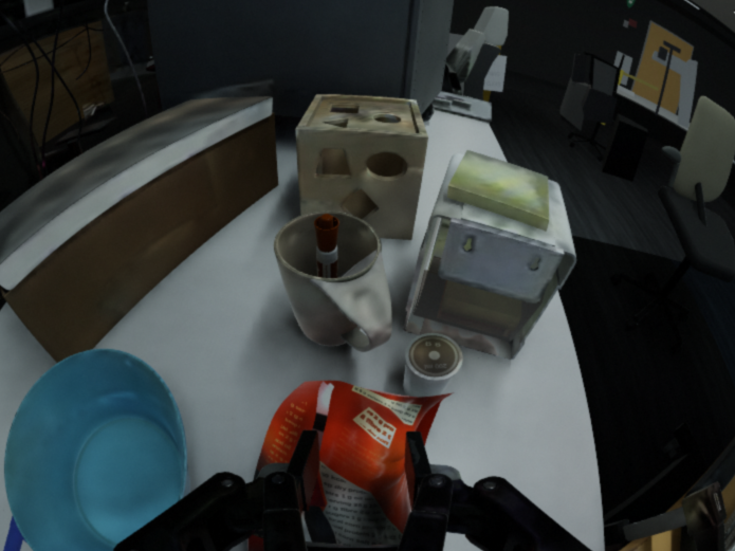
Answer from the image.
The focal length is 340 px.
camera-to-plastic box at (522, 280) distance (inches) = 9.4
viewer distance to the wooden shape sorter box at (346, 184) (inches) = 14.8
range to the long cardboard box at (95, 203) (inches) = 9.5
